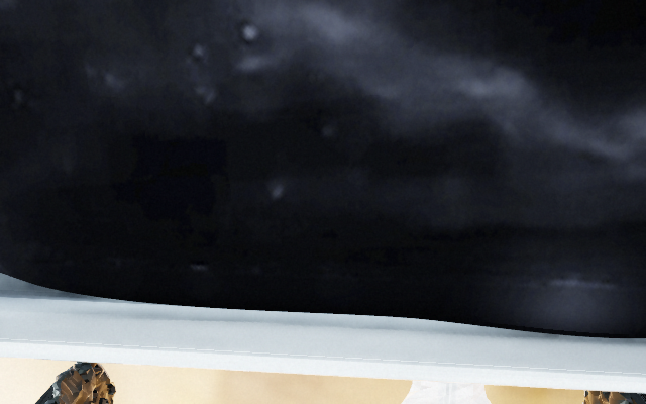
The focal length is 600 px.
How big is the sideways gap from the hand to the spot at pixel (56,57), and which way, in m? Number only. Count right as positive.
-0.054
From where this photo was taken, how far away is the spot at pixel (104,41), in m? Number only.
0.110
Should the hand be moved left or right to match up with the spot at pixel (104,41)?
left
Current distance from fingertips to the spot at pixel (628,26), in m? Number only.
0.078
Along the line the hand is pointing, how far ahead of the fingertips does the spot at pixel (56,57) lie, in m? Number only.
0.038
